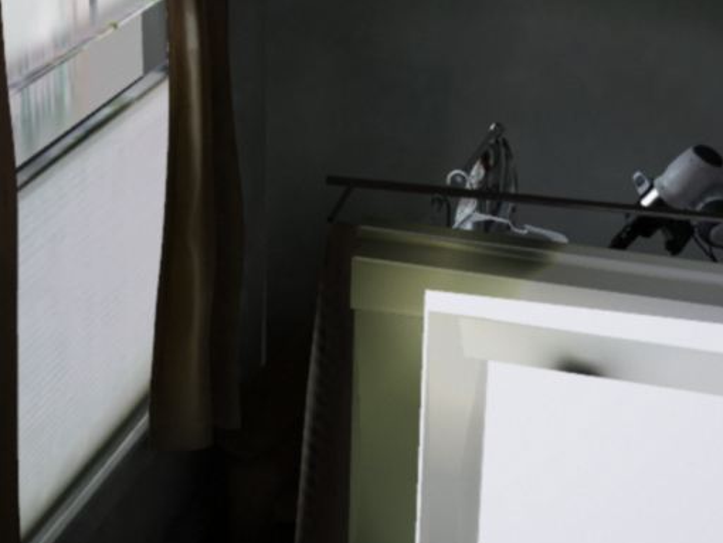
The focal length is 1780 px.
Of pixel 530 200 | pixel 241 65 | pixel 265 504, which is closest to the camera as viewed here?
pixel 530 200

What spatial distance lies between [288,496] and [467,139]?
53.20 inches

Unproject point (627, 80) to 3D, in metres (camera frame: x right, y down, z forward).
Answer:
(0.820, -0.591, 5.483)

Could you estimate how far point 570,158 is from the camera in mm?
5618

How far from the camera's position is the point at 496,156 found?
13.735ft

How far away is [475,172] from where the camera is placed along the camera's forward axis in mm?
4178

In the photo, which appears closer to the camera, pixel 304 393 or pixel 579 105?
pixel 304 393

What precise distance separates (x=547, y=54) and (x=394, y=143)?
58.6 centimetres

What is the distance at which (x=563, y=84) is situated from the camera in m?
5.537

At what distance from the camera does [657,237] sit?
5.644 m

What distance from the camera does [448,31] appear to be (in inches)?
219.15

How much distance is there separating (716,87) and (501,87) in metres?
0.666

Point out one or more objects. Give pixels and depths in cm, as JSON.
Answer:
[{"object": "white hanger", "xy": [468, 217], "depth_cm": 397.9}]

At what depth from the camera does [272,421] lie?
16.340ft

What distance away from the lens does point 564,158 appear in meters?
5.623

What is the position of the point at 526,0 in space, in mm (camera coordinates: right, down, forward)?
(509, -834, 5470)

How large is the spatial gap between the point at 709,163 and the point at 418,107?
209.3 cm

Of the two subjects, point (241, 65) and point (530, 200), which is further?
point (241, 65)
